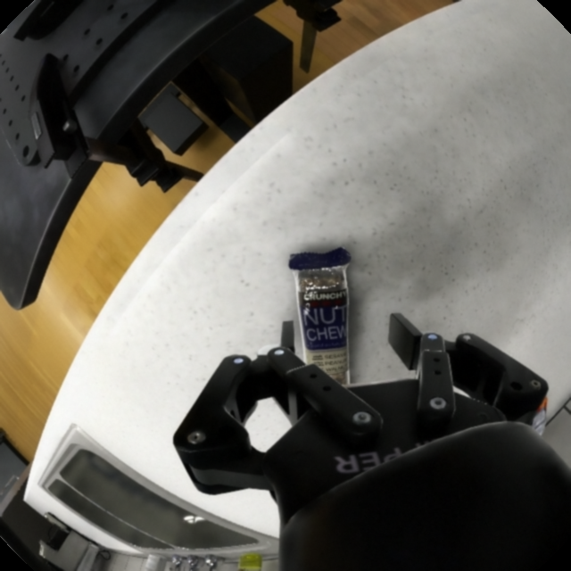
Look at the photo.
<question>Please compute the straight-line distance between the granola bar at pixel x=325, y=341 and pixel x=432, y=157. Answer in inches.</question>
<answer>6 inches</answer>
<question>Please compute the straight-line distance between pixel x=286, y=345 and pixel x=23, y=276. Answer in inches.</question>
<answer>10 inches</answer>
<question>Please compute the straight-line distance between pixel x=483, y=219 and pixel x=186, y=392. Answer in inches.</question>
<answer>12 inches</answer>
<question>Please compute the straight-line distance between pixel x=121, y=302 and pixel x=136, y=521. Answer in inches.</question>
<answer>29 inches</answer>
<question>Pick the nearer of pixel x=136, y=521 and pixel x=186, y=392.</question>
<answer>Pixel x=186, y=392</answer>
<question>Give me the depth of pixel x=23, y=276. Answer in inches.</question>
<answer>6 inches</answer>
